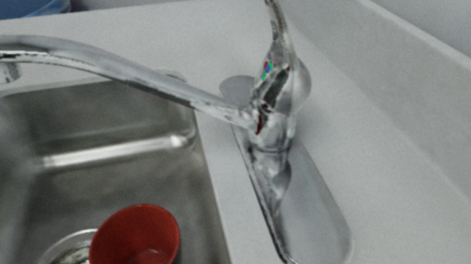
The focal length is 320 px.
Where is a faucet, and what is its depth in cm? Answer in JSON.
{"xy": [316, 227], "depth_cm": 23.8}
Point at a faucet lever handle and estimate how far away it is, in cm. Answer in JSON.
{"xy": [278, 80], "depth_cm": 24.1}
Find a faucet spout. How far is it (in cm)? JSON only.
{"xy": [0, 53], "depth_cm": 19.4}
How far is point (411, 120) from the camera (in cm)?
31.8
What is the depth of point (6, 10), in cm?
110.6
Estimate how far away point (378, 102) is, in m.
0.364
